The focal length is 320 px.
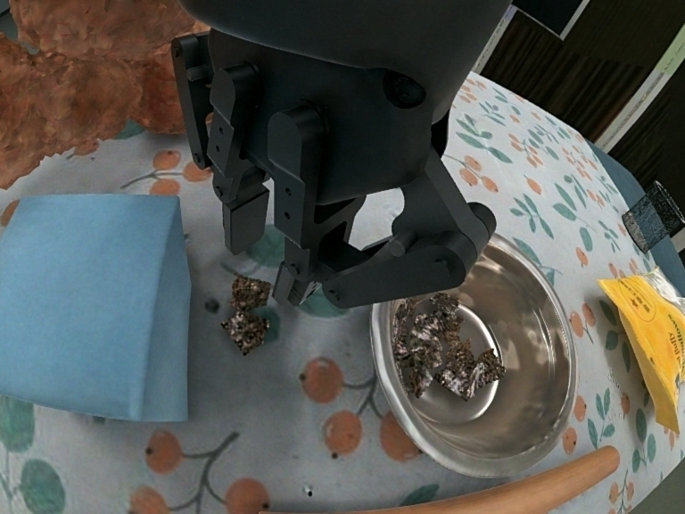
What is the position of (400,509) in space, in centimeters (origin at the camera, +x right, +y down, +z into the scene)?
(2.6, 11.2, 10.8)

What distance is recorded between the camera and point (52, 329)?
0.062 m

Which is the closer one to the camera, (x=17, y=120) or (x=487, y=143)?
(x=17, y=120)

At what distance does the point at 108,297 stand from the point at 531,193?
373mm

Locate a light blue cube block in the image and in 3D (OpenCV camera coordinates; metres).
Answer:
(95, 348), at (-0.067, 0.025, 0.065)

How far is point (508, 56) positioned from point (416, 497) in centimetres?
125.3

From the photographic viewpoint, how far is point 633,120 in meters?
0.585

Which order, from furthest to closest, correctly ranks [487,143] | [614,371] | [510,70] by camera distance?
1. [510,70]
2. [487,143]
3. [614,371]

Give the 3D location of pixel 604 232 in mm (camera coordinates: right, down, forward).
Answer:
(365, -34, 336)

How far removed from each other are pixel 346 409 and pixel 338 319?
4.8 cm

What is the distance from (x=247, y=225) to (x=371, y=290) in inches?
3.24

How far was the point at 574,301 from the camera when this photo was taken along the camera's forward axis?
0.776 ft

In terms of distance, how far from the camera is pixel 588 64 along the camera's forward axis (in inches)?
25.10

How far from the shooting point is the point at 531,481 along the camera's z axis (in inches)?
4.81

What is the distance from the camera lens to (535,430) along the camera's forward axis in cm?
12.2

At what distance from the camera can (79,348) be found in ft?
0.208

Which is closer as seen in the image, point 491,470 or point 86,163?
point 491,470

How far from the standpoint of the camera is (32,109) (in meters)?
0.083
